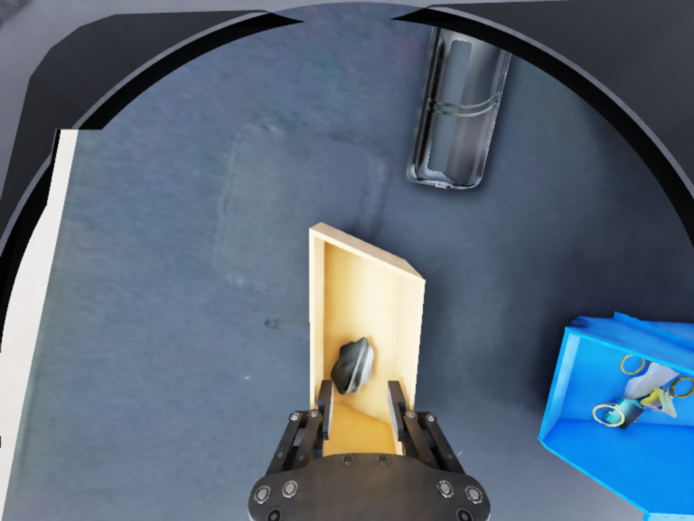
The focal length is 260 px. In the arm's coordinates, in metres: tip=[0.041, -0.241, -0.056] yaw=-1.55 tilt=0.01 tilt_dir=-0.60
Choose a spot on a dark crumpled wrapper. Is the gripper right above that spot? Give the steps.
Dark crumpled wrapper: pixel (358, 358)
Where the gripper would land: (359, 372)
Offset right in the picture ≈ -0.002 m
Offset up in the picture ≈ 0.011 m
Picture right, in the arm's axes = (cos(yaw), sin(yaw)) = (cos(-1.55), sin(-1.55)) = (0.021, -1.000)
Picture up, in the arm's axes = (-sin(yaw), cos(yaw)) = (1.000, 0.021)
Move = offset right * picture right + offset up * picture up = -0.002 * (0.021, -1.000) + 0.011 * (1.000, 0.021) = (0.011, 0.002) m
New position = tip + move = (0.041, -0.241) + (0.011, 0.002) = (0.052, -0.239) m
Distance to move = sqrt(0.011^2 + 0.002^2) = 0.011 m
Lined up (within 0.02 m)? 0.011 < 0.02, so yes
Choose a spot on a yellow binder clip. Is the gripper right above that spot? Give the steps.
Yellow binder clip: pixel (665, 399)
Where the gripper would land: (359, 372)
Offset right in the picture ≈ 0.261 m
Offset up in the picture ≈ -0.035 m
Picture right, in the arm's axes = (cos(yaw), sin(yaw)) = (cos(-1.55), sin(-1.55)) = (0.021, -1.000)
Picture up, in the arm's axes = (-sin(yaw), cos(yaw)) = (1.000, 0.021)
Move = offset right * picture right + offset up * picture up = 0.261 * (0.021, -1.000) + (-0.035) * (1.000, 0.021) = (-0.030, -0.262) m
New position = tip + move = (0.041, -0.241) + (-0.030, -0.262) = (0.011, -0.503) m
Distance to move = sqrt((-0.030)^2 + (-0.262)^2) = 0.264 m
Lined up (within 0.02 m)? 0.264 >= 0.02, so no
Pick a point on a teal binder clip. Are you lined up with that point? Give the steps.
Teal binder clip: pixel (623, 404)
Where the gripper would land: (359, 372)
Offset right in the picture ≈ 0.228 m
Offset up in the picture ≈ -0.043 m
Picture right, in the arm's axes = (cos(yaw), sin(yaw)) = (cos(-1.55), sin(-1.55)) = (0.021, -1.000)
Picture up, in the arm's axes = (-sin(yaw), cos(yaw)) = (1.000, 0.021)
Move = offset right * picture right + offset up * picture up = 0.228 * (0.021, -1.000) + (-0.043) * (1.000, 0.021) = (-0.038, -0.229) m
New position = tip + move = (0.041, -0.241) + (-0.038, -0.229) = (0.003, -0.470) m
Distance to move = sqrt((-0.038)^2 + (-0.229)^2) = 0.232 m
Lined up (within 0.02 m)? 0.232 >= 0.02, so no
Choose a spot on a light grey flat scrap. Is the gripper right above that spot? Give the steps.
Light grey flat scrap: pixel (637, 389)
Where the gripper would land: (359, 372)
Offset right in the picture ≈ 0.239 m
Offset up in the picture ≈ -0.029 m
Picture right, in the arm's axes = (cos(yaw), sin(yaw)) = (cos(-1.55), sin(-1.55)) = (0.021, -1.000)
Picture up, in the arm's axes = (-sin(yaw), cos(yaw)) = (1.000, 0.021)
Move = offset right * picture right + offset up * picture up = 0.239 * (0.021, -1.000) + (-0.029) * (1.000, 0.021) = (-0.024, -0.240) m
New position = tip + move = (0.041, -0.241) + (-0.024, -0.240) = (0.017, -0.481) m
Distance to move = sqrt((-0.024)^2 + (-0.240)^2) = 0.241 m
Lined up (within 0.02 m)? 0.241 >= 0.02, so no
